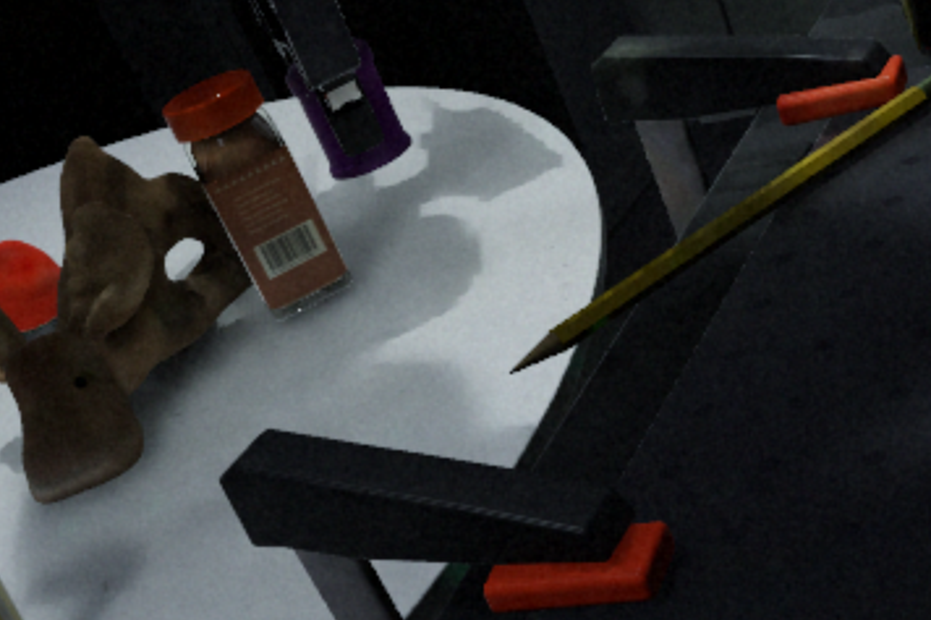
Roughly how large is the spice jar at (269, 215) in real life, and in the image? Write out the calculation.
True size ≈ 8.9 cm
Edge pixels: (227, 131), (313, 304)
Size in pixels = √((313 - 227)² + (304 - 131)²) = 193 px
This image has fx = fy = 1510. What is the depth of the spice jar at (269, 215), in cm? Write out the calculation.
Distance = focal length × true size / size in pixels = 1510 × 8.9 / 193 = 69.6 cm
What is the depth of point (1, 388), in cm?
78.7
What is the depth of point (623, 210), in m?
2.608
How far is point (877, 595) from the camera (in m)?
0.296
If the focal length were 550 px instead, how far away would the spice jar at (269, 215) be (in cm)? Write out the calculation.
Distance = focal length × true size / size in pixels = 550 × 8.9 / 193 = 25.4 cm
